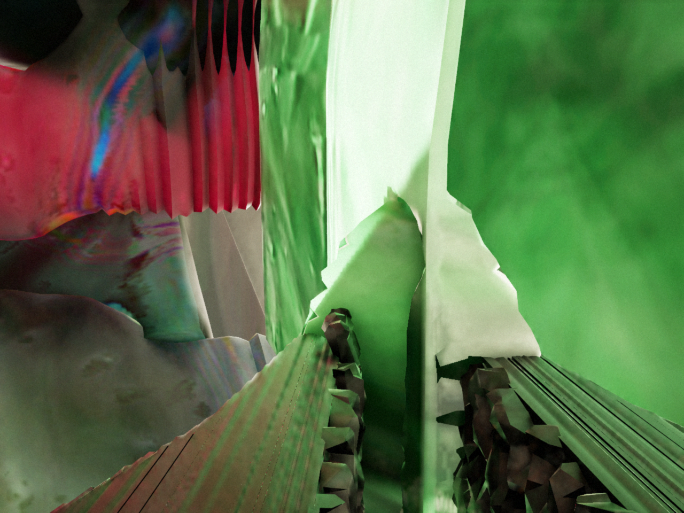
- Tell me the distance between the camera and the point at (2, 187). Measure in mm. Just the number.
= 323
- How far off is the point at (294, 312) from whoever took this picture (mm)? Just the number.
= 258
- Estimate depth: the point at (461, 318). Measure in mm. Just the number.
= 56
- Give an estimate of the distance between the point at (41, 356) and the point at (294, 312). Measure in mm. Just the number.
= 130
- Distance, the point at (461, 318) to the point at (86, 466) (mm)? Just the number.
= 276
- From the camera's point of view, is the point at (629, 4) or the point at (41, 356) farther away?
= point at (41, 356)
